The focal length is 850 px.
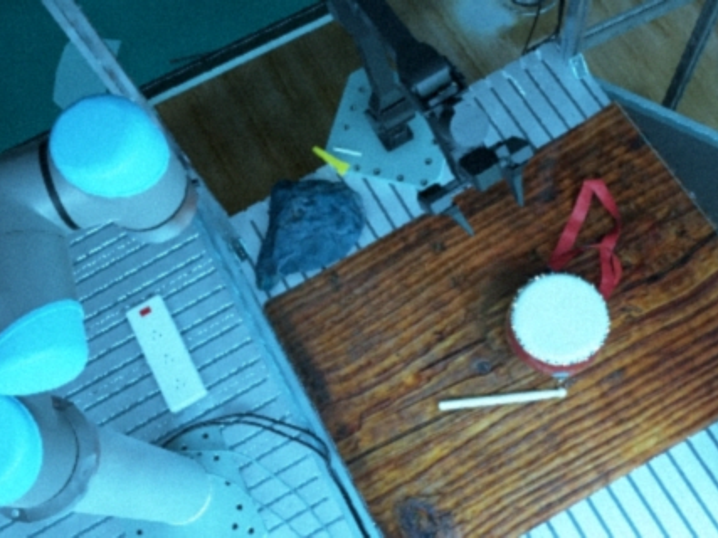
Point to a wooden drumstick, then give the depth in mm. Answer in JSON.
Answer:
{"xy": [459, 402], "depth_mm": 1541}

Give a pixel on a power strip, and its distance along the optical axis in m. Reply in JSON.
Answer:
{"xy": [148, 332], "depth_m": 1.588}

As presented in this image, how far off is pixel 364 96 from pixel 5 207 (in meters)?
1.217

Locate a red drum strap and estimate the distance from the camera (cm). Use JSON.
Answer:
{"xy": [609, 281], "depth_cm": 157.7}

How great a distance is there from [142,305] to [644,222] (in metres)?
0.964

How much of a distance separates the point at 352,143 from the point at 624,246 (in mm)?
568

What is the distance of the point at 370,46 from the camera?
1469 millimetres

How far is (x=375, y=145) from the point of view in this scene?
172.8 cm

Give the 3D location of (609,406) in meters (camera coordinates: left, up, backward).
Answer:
(-0.445, -0.243, -1.526)

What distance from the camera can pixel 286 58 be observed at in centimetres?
269.8

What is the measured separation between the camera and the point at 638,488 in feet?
4.866

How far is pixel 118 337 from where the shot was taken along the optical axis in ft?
5.300

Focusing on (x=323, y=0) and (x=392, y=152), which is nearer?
(x=392, y=152)

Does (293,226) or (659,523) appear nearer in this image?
(659,523)

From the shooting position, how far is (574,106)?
172.1cm

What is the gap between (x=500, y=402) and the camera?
1537 millimetres

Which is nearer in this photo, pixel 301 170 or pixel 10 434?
pixel 10 434

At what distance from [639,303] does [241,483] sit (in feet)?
2.593

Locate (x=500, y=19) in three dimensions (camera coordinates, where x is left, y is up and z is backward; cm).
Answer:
(-43.6, 77.2, -264.8)

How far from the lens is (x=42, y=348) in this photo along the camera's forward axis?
1.931ft
